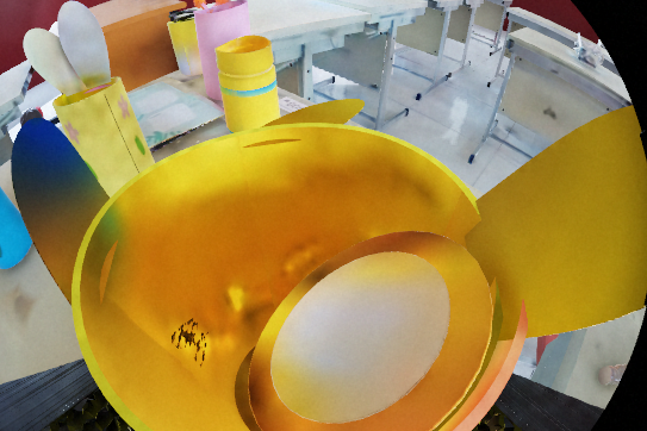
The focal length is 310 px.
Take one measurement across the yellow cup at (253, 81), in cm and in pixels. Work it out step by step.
Physical size: about 6.3 cm
Opposite edges: (220, 86), (276, 79)
Size in the image = sqrt((276 - 220)^2 + (86 - 79)^2) = 56 px
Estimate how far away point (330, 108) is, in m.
0.072
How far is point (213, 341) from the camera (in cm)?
10.5
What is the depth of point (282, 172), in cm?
7.8
